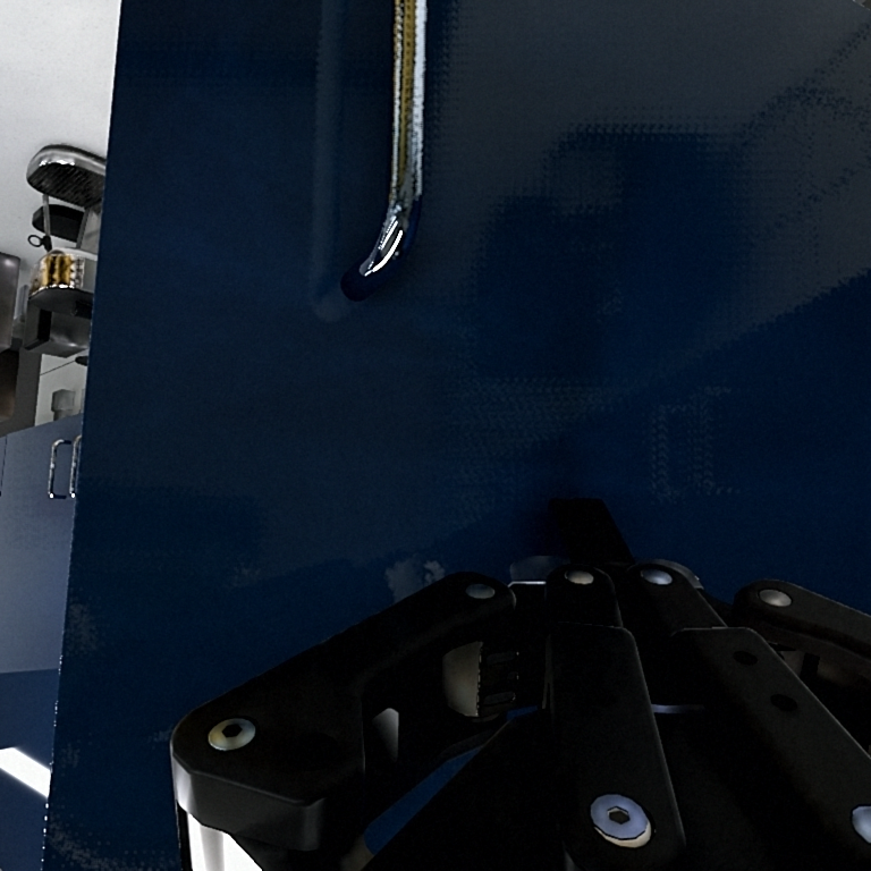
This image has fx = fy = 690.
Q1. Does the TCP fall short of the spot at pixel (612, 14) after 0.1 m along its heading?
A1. nope

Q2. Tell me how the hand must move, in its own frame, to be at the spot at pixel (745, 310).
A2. right by 0.062 m, up by 0.047 m, forward by 0.066 m

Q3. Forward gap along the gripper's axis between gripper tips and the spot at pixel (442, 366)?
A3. about 0.008 m

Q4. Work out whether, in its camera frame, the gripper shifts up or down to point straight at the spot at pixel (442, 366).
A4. up

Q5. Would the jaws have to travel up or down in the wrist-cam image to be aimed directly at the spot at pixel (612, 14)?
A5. up

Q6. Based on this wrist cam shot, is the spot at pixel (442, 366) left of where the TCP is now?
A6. yep

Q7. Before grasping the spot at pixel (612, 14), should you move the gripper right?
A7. yep

